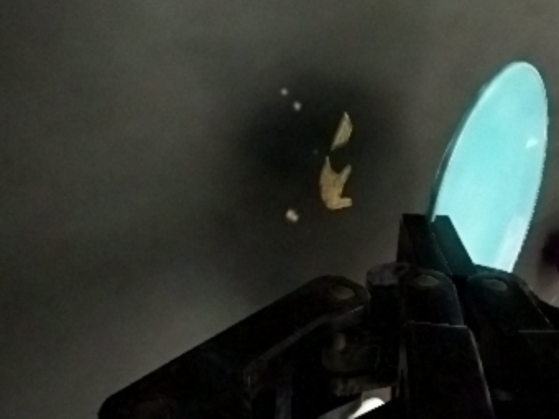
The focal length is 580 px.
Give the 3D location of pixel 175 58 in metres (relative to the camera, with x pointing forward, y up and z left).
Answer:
(0.170, 0.045, 0.031)

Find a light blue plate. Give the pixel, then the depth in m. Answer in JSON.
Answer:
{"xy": [477, 174], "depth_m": 0.198}

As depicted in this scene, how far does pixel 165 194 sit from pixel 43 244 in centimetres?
3.8

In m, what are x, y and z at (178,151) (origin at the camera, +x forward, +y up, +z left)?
(0.181, 0.018, 0.031)

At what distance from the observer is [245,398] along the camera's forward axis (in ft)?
0.299

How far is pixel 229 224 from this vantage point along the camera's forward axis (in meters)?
0.202

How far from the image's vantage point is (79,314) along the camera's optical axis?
0.177m

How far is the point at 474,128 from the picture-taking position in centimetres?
18.5

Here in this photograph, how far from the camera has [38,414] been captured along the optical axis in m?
0.180

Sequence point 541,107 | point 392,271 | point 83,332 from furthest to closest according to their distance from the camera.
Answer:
point 541,107, point 83,332, point 392,271

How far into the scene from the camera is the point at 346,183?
0.233m

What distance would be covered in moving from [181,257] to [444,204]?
87 mm

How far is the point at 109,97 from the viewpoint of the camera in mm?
162

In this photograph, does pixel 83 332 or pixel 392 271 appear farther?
pixel 83 332

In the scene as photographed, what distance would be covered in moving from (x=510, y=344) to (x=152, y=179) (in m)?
0.114

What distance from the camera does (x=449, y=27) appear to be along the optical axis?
244 millimetres

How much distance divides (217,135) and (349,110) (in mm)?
60

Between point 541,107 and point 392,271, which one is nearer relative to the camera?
point 392,271
